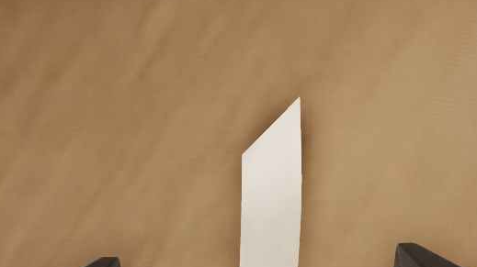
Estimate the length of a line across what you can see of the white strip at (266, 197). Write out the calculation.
Physical span ≈ 1.2 cm
Opposite edges: (241, 197), (301, 198)
Apparent span = √((301 − 241)² + (198 − 197)²) = 60 px
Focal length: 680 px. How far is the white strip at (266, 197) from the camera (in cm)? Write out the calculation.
Distance = focal length × physical span ÷ apparent span = 680 × 1.2 ÷ 60 = 13.6 cm
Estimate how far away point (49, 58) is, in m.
0.14
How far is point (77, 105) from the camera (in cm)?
14.1
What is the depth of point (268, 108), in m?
0.14
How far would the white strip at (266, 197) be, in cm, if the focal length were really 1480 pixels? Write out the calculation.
Distance = focal length × physical span ÷ apparent span = 1480 × 1.2 ÷ 60 = 29.6 cm
